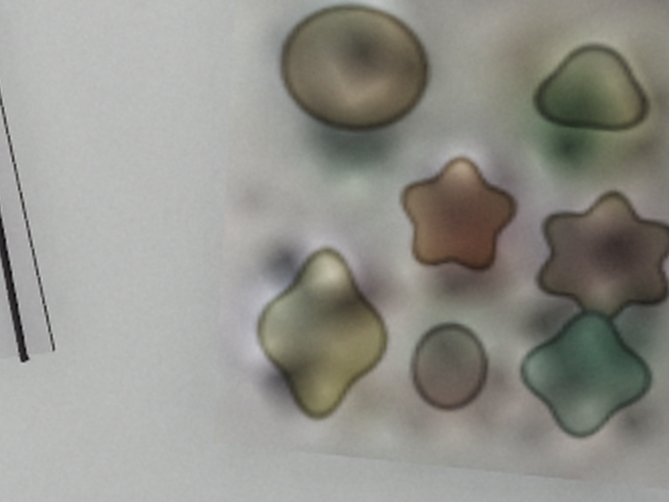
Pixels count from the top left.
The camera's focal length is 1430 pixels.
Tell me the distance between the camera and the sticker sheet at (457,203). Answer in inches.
Close to 8.2 inches.
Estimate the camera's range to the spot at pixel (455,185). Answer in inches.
Close to 8.2 inches.
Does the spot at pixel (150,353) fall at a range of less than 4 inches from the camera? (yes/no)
no
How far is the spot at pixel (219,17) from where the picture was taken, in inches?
The spot at pixel (219,17) sits about 8.2 inches away.
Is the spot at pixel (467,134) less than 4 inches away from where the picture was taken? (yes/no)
no
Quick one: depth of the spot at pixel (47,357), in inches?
Looks like 8.9 inches.
